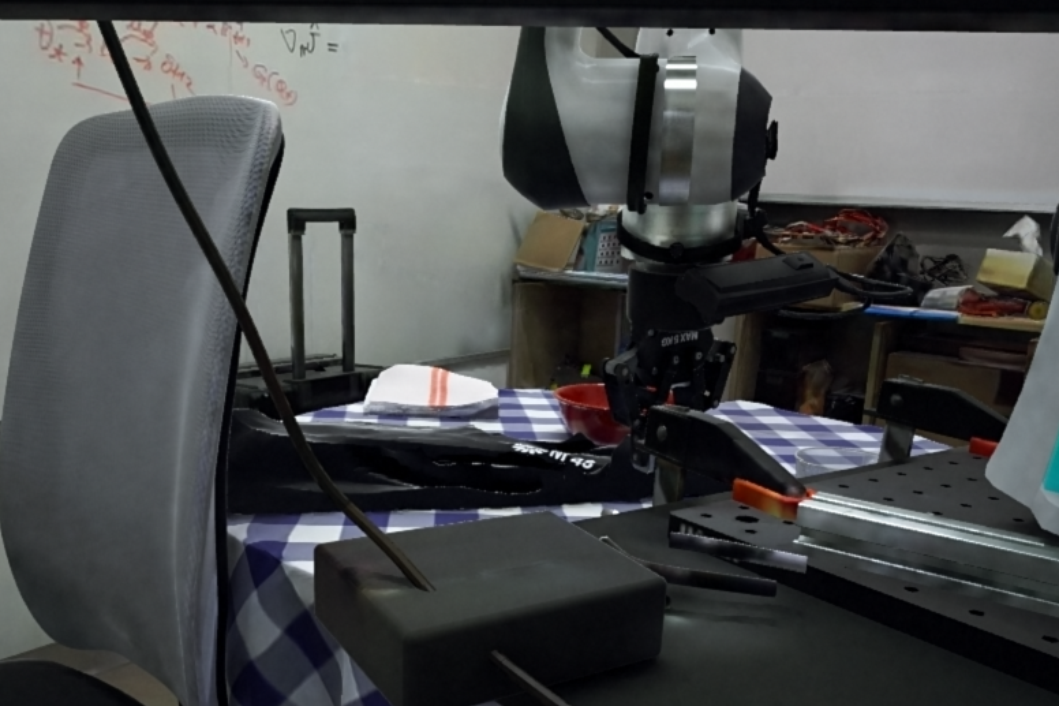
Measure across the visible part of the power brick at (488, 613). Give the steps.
Real size ≈ 10.8 cm
Endpoints: (333, 637), (667, 587)
Size in pixels = sqrt((667 - 333)^2 + (637 - 587)^2) = 338 px
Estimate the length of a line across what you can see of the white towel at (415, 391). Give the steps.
Real size ≈ 17.8 cm
Endpoints: (368, 390), (498, 393)
Size in pixels = sqrt((498 - 368)^2 + (393 - 390)^2) = 130 px
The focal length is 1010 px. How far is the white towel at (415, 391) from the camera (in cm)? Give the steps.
Distance = focal length * real size / size in pixels = 1010 * 17.8 / 130 = 138.3 cm
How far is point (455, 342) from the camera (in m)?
2.816
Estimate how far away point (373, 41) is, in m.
2.390
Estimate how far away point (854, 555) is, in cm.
39.2
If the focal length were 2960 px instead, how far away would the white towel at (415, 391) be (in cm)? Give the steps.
Distance = focal length * real size / size in pixels = 2960 * 17.8 / 130 = 405.3 cm
